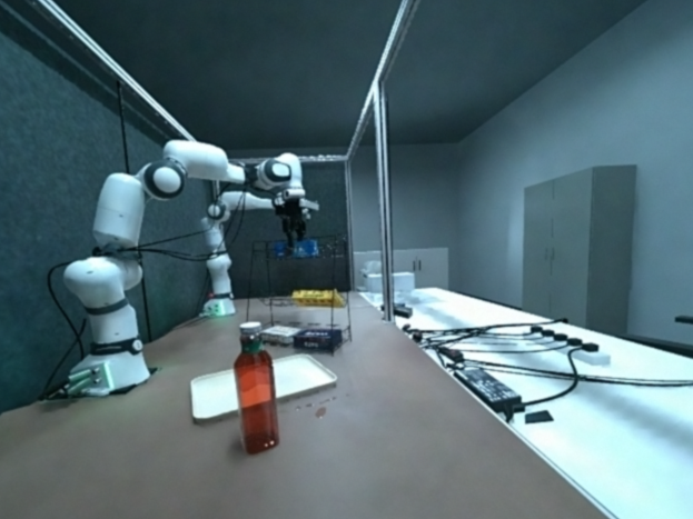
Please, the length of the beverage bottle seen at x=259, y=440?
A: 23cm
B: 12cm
A: 23cm

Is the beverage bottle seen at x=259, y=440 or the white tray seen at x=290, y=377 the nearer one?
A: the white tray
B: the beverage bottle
B: the beverage bottle

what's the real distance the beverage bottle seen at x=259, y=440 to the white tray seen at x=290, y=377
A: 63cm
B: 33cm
B: 33cm

